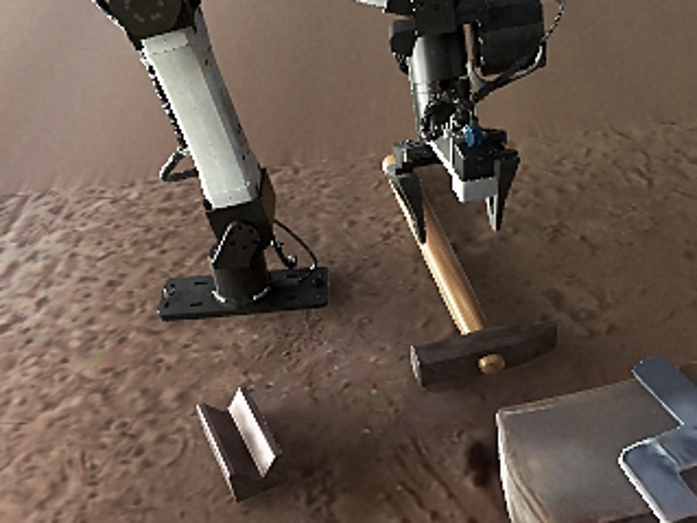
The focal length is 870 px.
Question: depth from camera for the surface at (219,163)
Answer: 88.4 centimetres

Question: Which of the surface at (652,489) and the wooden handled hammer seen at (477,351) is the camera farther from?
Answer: The wooden handled hammer seen at (477,351)

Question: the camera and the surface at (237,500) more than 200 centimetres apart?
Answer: No

